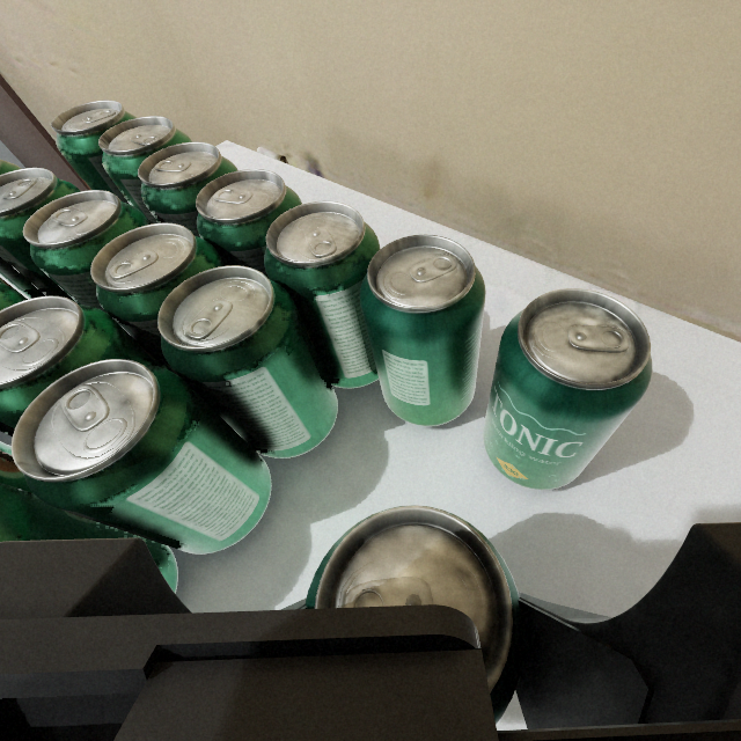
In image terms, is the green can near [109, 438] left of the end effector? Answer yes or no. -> Yes
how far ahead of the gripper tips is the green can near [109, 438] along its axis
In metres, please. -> ~0.032m
